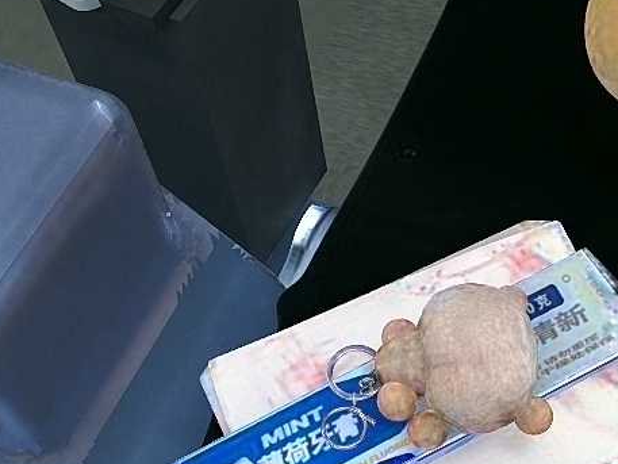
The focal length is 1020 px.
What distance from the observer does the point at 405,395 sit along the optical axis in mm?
452

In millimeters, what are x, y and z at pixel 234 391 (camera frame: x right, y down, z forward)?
(-39, 84, 538)

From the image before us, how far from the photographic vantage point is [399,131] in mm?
635

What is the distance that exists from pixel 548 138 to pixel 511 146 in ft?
0.074

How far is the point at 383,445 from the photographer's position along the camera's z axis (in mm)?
470

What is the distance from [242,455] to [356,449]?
0.053 metres

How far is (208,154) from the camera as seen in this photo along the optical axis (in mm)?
849

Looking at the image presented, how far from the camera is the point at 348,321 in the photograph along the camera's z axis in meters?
0.554

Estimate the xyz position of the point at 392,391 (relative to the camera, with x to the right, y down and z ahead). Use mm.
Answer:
(37, 71, 453)

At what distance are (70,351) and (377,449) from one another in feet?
0.893

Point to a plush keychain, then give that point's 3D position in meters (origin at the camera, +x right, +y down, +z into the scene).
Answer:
(490, 338), at (0.078, 0.046, 0.439)

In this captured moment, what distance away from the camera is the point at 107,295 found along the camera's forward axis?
27.04 inches

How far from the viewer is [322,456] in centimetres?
47.0

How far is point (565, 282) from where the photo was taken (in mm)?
507

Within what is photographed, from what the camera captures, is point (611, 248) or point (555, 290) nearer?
point (555, 290)

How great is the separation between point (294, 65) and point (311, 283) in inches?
14.32
